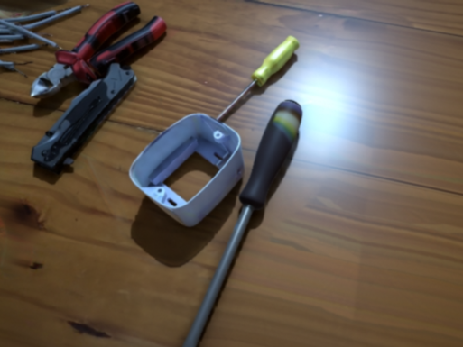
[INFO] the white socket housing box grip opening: 0.089 m.
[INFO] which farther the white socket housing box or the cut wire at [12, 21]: The cut wire.
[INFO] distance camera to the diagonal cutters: 0.421 m.
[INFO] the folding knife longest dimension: 0.136 m.
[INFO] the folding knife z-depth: 0.390 m.
